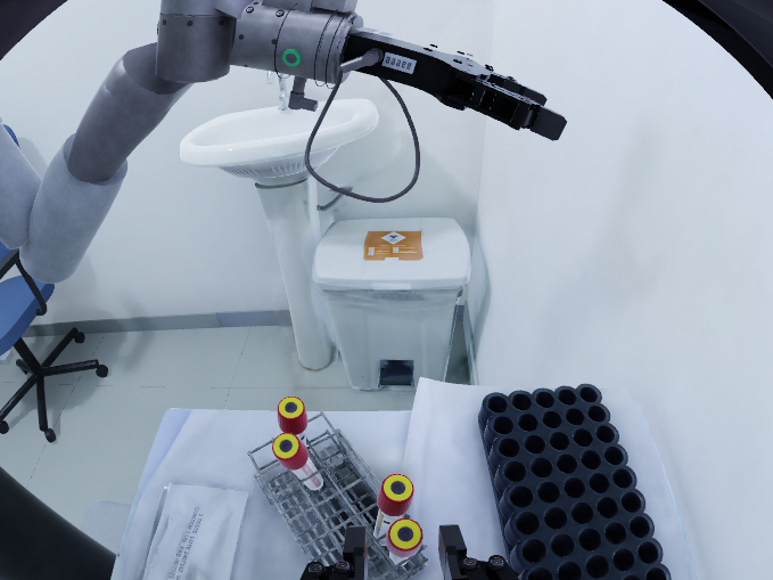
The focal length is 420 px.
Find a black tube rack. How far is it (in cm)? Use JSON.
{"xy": [578, 492], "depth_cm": 24.6}
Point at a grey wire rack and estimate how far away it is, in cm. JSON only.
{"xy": [366, 480], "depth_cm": 26.0}
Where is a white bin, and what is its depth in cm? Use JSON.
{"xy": [380, 268], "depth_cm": 97.9}
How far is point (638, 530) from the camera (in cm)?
22.5
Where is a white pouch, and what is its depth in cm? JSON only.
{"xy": [218, 554], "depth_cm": 23.1}
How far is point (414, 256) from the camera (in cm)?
100.2
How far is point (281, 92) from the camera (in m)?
0.93
